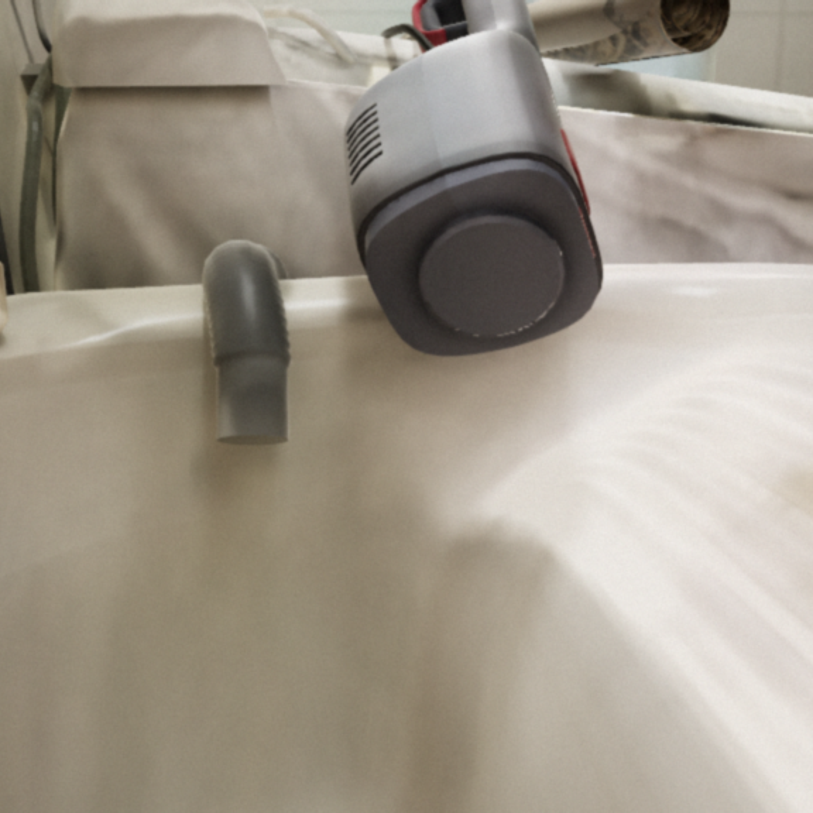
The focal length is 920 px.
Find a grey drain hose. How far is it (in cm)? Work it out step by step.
Position in the image: (243, 417)
Edge pixels: (212, 344), (289, 340)
Size in pixels = √((289 - 212)² + (344 - 340)²) = 77 px
Actual size ≈ 3.2 cm
Distance = focal length × actual size / size in pixels = 920 × 3.2 / 77 = 38.2 cm
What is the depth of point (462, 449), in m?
0.450
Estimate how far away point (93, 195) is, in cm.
49.0
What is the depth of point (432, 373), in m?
0.441
